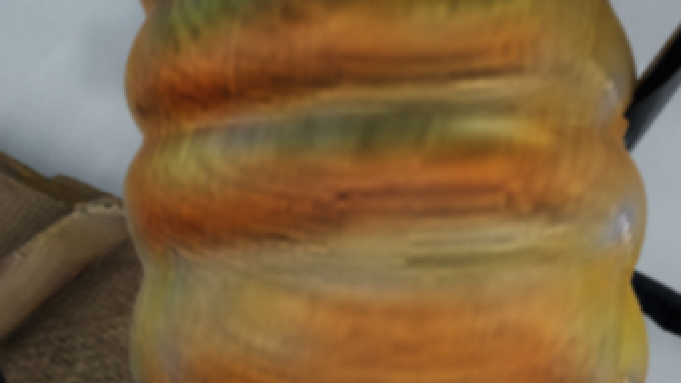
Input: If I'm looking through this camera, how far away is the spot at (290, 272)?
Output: 4.4 inches
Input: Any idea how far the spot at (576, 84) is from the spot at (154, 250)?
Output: 2.1 inches
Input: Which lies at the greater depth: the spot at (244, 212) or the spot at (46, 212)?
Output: the spot at (46, 212)
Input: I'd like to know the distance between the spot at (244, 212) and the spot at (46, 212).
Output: 6.5 inches
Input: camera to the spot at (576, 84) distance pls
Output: 4.4 inches
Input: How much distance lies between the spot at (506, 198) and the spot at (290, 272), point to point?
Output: 1.0 inches
